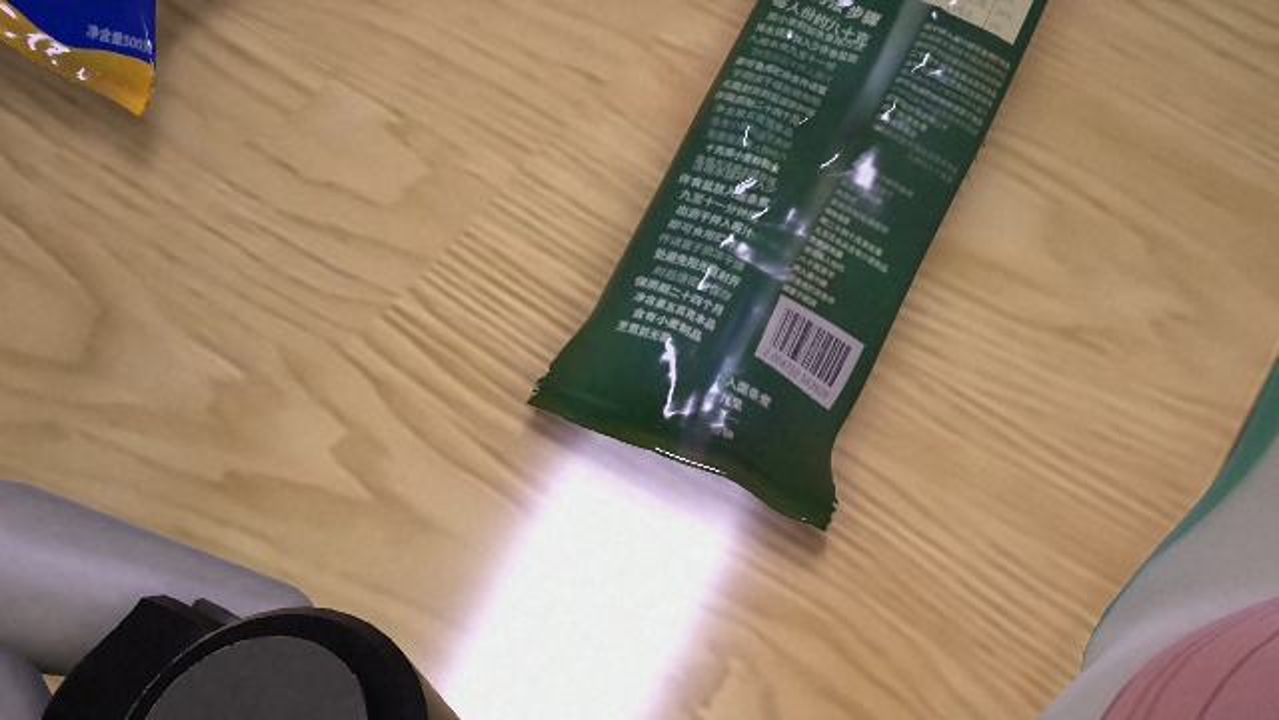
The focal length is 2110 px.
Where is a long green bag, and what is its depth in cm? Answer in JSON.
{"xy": [876, 139], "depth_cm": 65.1}
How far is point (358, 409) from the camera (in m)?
0.627
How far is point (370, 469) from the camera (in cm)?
62.1
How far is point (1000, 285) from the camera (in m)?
0.661
